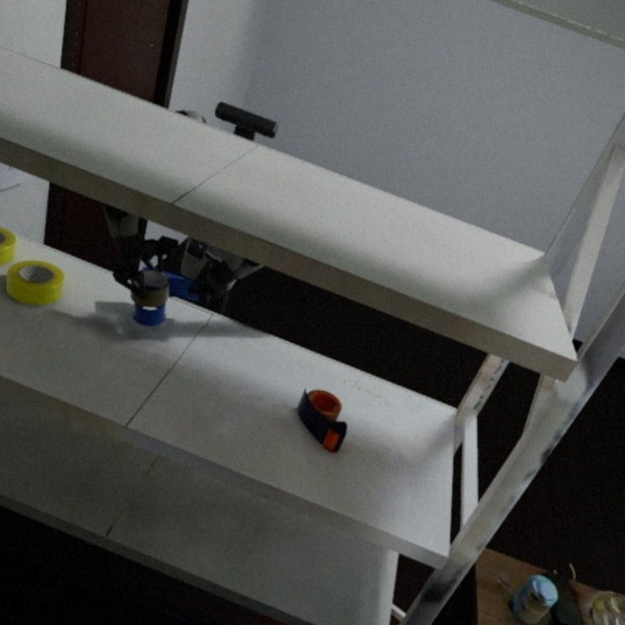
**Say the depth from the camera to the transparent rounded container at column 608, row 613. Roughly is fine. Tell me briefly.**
It's about 1.7 m away.

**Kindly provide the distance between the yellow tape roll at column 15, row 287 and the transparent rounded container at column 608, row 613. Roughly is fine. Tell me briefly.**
About 1.8 m, straight-line.

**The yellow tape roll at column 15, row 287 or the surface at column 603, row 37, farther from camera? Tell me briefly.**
The yellow tape roll at column 15, row 287 is further.

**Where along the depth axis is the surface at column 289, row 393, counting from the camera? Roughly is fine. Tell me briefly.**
1.5 m, roughly.

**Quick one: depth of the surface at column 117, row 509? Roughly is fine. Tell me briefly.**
Roughly 1.5 m.

